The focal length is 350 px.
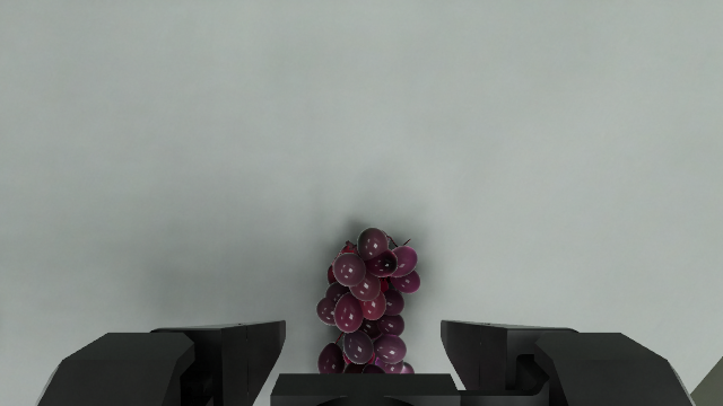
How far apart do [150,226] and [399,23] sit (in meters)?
0.193

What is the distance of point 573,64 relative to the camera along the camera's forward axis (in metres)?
0.223

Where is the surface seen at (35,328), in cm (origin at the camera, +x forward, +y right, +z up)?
(21.6, -20.3, -7.9)

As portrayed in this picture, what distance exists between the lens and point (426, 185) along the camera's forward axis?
0.749 feet

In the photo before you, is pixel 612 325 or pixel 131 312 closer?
pixel 131 312

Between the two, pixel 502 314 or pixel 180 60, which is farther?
pixel 502 314

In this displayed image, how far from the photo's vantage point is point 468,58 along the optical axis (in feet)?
0.701

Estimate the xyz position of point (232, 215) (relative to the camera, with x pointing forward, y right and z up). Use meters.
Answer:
(0.216, -0.081, -0.008)

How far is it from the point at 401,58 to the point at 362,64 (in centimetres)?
2.4

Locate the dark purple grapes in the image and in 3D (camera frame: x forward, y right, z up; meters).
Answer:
(353,272), at (0.184, -0.005, -0.037)

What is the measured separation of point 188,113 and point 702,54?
33.5cm

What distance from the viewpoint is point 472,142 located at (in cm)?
22.6

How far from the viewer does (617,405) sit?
0.093 m

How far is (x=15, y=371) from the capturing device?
220 mm

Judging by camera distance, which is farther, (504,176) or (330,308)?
(504,176)

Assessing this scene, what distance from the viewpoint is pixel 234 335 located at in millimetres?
132

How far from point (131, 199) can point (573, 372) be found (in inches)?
9.08

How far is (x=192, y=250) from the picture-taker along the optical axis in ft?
0.714
